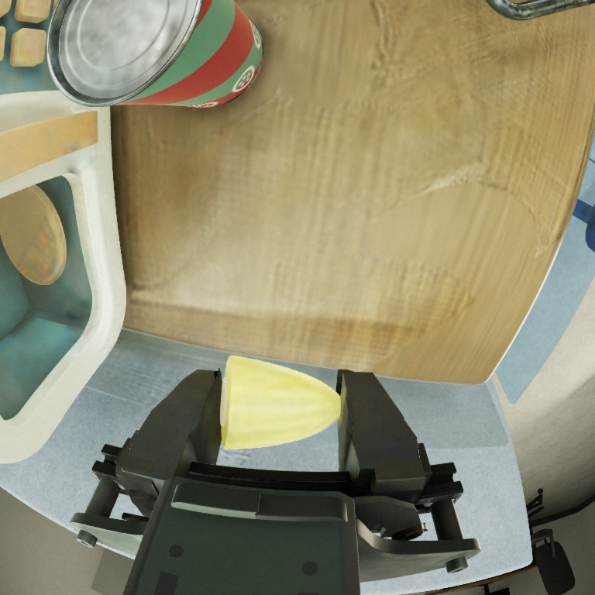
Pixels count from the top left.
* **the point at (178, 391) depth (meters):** 0.09
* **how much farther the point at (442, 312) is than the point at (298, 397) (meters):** 0.10
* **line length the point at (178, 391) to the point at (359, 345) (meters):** 0.14
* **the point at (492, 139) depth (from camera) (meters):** 0.13
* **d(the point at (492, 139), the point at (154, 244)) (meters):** 0.21
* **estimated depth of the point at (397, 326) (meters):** 0.19
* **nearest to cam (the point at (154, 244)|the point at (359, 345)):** point at (154, 244)
